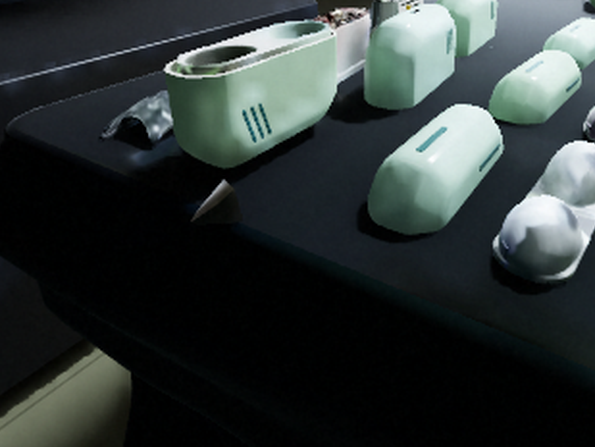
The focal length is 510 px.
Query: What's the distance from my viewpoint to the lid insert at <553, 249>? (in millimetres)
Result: 100 mm
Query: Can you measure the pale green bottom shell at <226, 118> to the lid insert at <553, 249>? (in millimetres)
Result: 81 mm
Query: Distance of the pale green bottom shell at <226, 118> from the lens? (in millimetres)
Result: 130 mm
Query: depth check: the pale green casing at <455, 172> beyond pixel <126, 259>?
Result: Nope
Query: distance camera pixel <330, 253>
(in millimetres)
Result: 116 mm
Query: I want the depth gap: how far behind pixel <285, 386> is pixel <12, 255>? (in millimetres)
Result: 48 mm
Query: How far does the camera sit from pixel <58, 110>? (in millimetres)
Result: 193 mm
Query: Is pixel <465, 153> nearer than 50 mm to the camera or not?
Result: Nope
